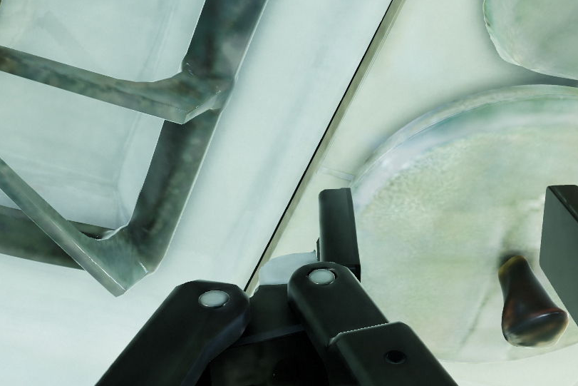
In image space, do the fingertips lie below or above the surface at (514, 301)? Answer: above
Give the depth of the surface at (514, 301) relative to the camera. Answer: 28.6cm
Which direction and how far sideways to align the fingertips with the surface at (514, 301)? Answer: 4.9cm right
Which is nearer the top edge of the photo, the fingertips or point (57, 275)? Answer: the fingertips
